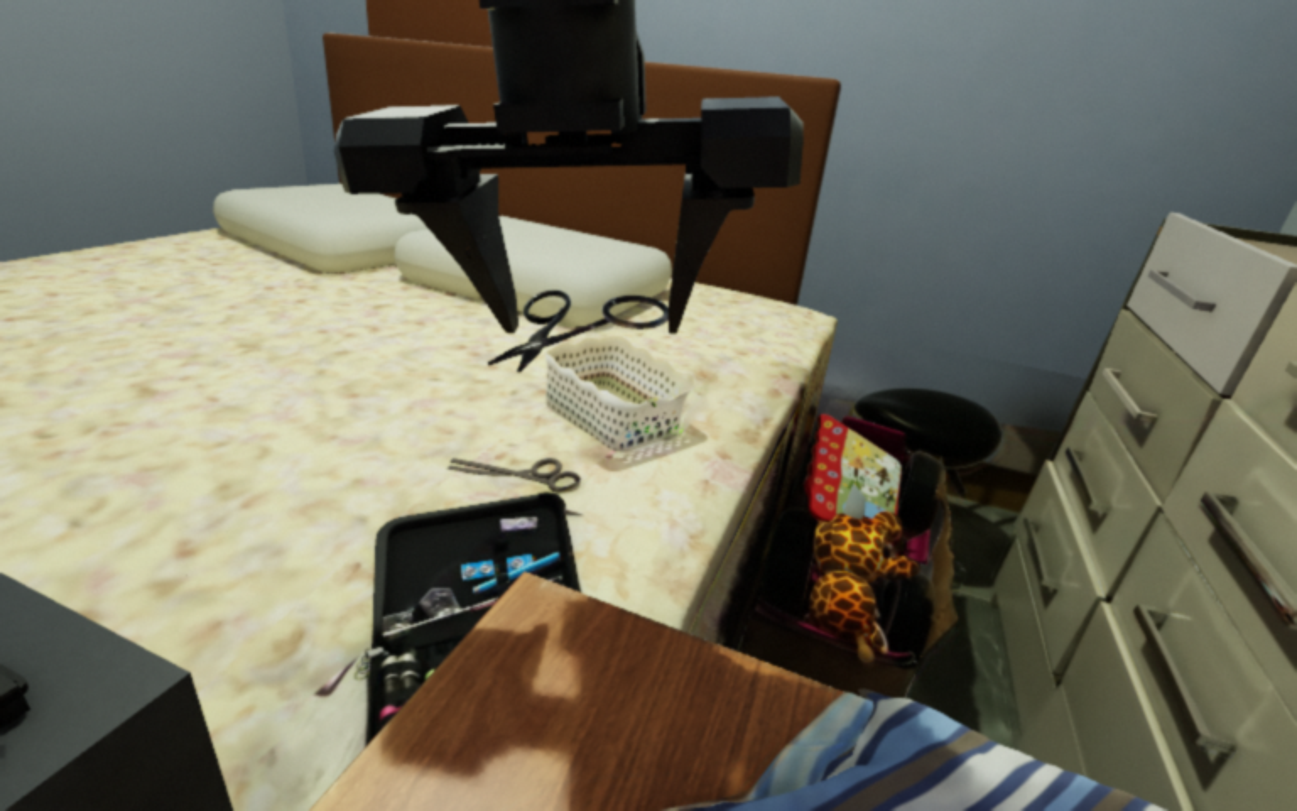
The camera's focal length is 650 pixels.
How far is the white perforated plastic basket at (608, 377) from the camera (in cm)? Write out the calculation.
Physical size ≈ 20.9 cm
Opposite edges: (545, 353), (679, 427)
Apparent size = √((679 - 545)² + (427 - 353)²) = 153 px
Distance from the camera = focal length × physical size / apparent size = 650 × 20.9 / 153 = 88.8 cm
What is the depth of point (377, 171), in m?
0.26
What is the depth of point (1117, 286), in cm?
165.0
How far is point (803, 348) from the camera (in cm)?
129.5
